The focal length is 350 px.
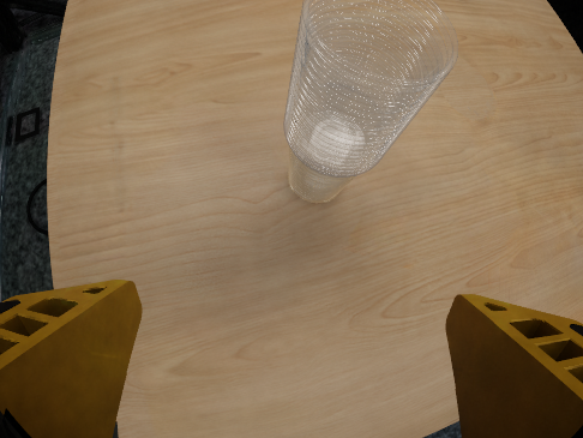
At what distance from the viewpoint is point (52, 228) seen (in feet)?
0.900

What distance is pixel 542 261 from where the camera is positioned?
1.027 feet

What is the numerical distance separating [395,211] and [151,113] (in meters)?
0.246

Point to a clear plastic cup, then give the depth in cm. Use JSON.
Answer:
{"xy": [299, 179], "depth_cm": 25.9}

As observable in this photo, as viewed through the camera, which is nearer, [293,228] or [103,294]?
[103,294]

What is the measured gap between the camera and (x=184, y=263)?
28.0 centimetres

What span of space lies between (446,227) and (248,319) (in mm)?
197

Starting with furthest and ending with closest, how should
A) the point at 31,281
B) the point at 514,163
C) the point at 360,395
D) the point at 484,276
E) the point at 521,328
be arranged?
the point at 31,281
the point at 514,163
the point at 484,276
the point at 360,395
the point at 521,328

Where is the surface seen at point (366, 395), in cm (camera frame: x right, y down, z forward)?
(6.2, 14.8, 26.6)

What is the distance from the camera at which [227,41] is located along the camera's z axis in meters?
0.340

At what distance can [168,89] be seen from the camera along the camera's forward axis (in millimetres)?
319

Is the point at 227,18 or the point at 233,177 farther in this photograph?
the point at 227,18

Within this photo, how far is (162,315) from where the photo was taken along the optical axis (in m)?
0.268

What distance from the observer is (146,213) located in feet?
0.943

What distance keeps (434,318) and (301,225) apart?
14.5cm

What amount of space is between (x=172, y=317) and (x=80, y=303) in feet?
0.676

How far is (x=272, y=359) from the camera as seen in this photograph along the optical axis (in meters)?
0.268

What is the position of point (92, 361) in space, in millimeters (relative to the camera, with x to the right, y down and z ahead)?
(-50, 36, 74)
